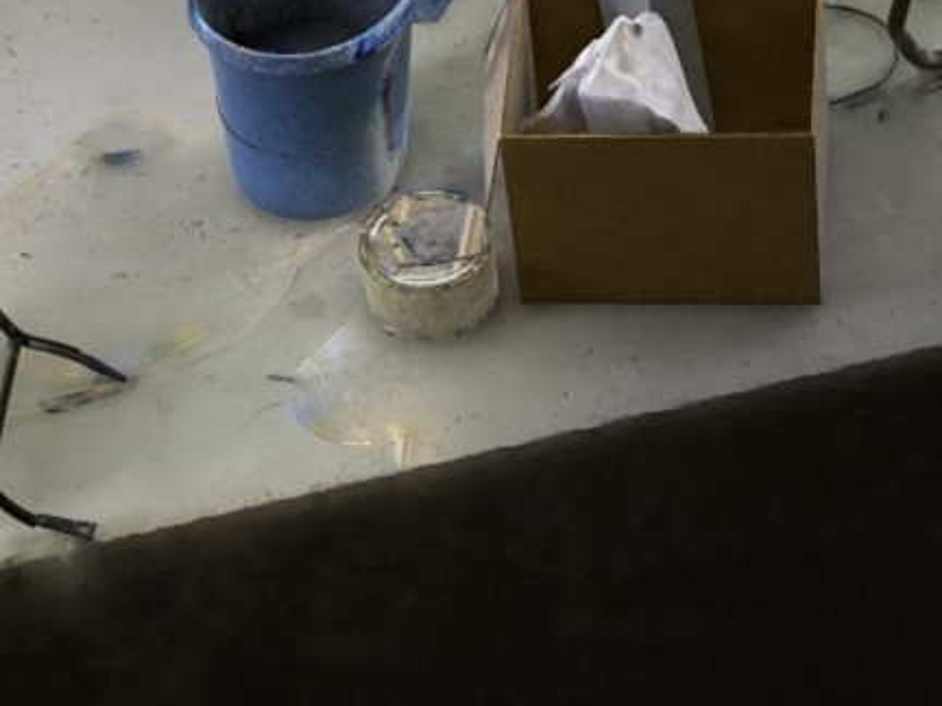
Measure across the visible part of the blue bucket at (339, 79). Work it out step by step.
Actual size ≈ 25.0 cm
Edges: (200, 39), (409, 63)
Size in the image = √((409 − 200)² + (63 − 39)²) = 210 px
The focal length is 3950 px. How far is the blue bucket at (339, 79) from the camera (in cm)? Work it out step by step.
Distance from the camera = focal length × actual size / size in the image = 3950 × 25.0 / 210 = 470.2 cm
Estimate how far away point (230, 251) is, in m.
4.665
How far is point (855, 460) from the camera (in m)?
4.352
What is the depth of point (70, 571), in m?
4.373
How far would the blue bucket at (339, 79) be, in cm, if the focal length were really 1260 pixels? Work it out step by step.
Distance from the camera = focal length × actual size / size in the image = 1260 × 25.0 / 210 = 150.0 cm
